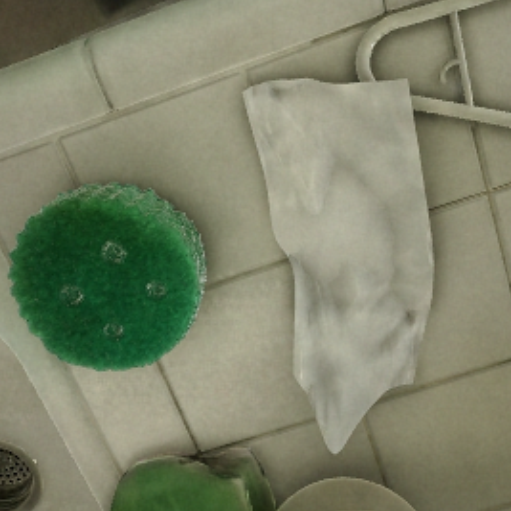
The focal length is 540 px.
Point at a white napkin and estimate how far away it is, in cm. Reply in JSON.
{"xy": [355, 307], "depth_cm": 32.2}
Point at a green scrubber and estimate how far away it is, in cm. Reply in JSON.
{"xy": [138, 293], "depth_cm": 28.3}
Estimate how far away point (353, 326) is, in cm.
31.8
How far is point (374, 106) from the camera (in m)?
0.279
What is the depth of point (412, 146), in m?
0.271
